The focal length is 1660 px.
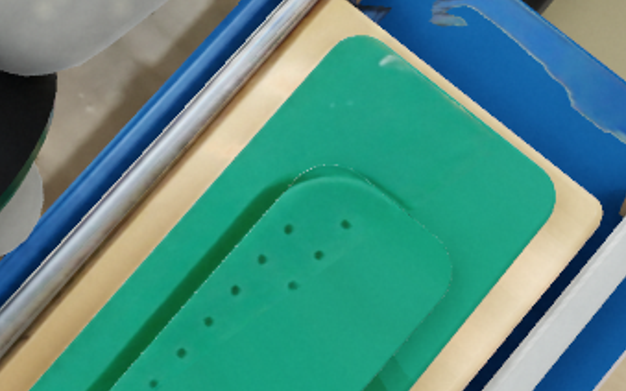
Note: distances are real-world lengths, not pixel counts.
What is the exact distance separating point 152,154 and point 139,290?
3.8 cm

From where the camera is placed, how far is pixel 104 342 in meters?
0.44

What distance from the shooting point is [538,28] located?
47.9cm

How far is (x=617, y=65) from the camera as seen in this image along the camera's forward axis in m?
1.45

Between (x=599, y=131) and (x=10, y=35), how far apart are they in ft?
0.69

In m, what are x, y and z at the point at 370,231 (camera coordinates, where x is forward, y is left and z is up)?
(0.437, -0.015, -0.009)

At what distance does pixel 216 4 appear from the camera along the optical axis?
0.58 meters

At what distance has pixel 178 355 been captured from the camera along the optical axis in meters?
0.43

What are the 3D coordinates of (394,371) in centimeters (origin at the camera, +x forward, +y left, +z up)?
(42.9, -2.1, -4.5)

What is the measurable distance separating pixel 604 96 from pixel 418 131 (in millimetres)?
64

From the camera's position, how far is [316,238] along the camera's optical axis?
1.434 feet

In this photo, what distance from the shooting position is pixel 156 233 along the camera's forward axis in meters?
0.45

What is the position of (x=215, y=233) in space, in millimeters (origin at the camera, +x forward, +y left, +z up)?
(441, 26, -10)

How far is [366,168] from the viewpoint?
442mm

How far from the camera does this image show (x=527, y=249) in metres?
0.44
